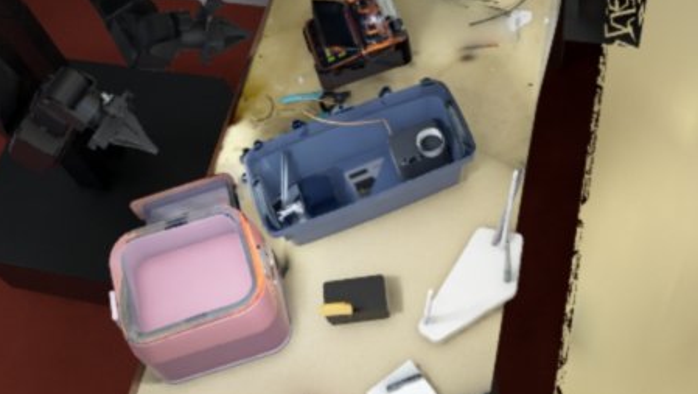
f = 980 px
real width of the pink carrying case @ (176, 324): 1.0 feet.
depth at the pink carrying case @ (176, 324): 5.0 feet.
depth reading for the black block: 5.2 feet.
